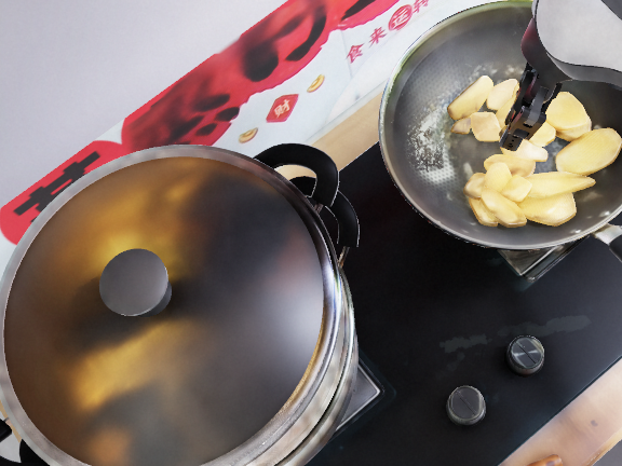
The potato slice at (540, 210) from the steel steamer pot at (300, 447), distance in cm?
40.0cm
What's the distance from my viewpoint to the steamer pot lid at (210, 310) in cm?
65.5cm
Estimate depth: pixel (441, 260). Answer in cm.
100.2cm
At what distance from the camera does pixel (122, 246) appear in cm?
69.0cm
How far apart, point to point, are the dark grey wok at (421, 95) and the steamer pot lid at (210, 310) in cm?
45.5cm
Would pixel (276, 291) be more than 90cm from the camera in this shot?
No
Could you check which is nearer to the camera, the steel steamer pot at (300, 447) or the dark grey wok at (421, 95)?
The steel steamer pot
